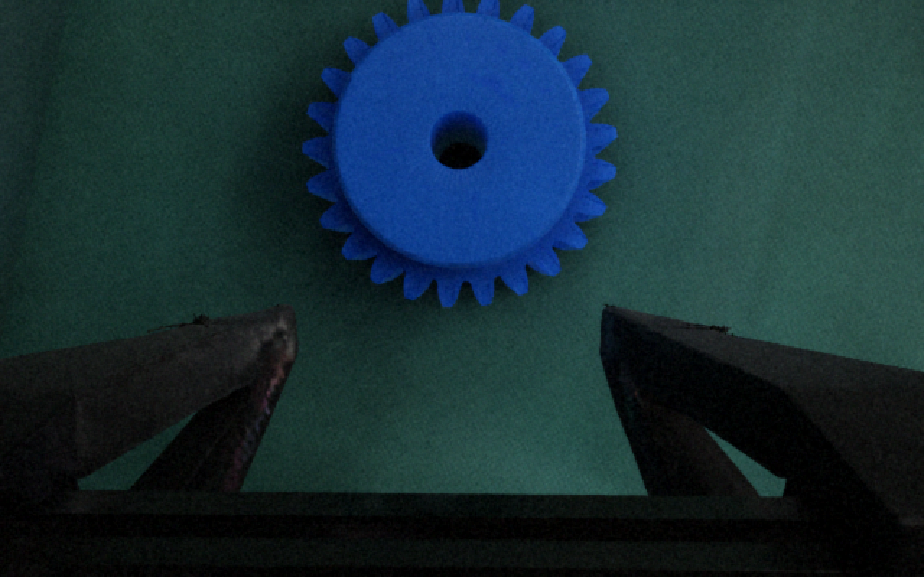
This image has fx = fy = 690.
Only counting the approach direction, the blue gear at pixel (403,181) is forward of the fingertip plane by 0.02 m.
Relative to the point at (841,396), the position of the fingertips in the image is higher.
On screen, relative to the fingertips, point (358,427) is lower.
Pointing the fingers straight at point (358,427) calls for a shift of 0.03 m left and 0.06 m down.
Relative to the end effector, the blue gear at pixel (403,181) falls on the left.
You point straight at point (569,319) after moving 0.04 m right and 0.03 m down.
